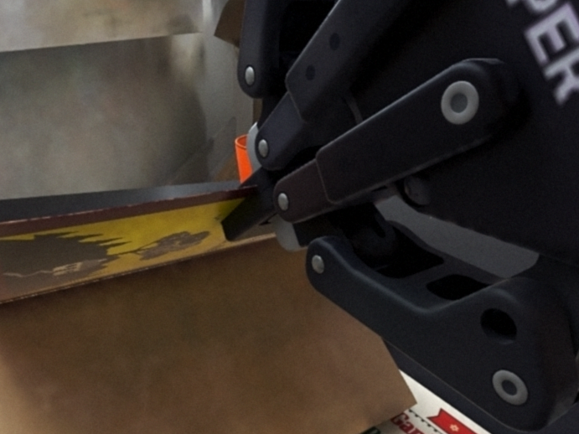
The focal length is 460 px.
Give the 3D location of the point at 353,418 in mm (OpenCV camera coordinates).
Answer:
(29, 94, 217)

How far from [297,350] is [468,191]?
0.163 m

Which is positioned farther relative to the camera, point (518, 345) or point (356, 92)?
point (356, 92)

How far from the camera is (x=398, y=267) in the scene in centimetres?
12.2

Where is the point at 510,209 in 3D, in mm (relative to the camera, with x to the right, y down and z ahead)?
(33, -1, 75)

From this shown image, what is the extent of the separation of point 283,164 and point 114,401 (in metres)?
0.126

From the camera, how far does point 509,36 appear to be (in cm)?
7.1

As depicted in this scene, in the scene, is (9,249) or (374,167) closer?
(374,167)

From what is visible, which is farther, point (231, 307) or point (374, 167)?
point (231, 307)

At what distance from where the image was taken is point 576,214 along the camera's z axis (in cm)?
6.8

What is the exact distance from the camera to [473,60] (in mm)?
70

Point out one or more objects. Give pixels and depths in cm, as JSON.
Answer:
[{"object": "book", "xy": [255, 385], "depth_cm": 20.7}]

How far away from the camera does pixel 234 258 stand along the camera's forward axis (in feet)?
0.770

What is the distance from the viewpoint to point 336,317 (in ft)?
0.800

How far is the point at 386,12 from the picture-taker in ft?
0.259

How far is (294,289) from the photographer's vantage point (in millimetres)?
242
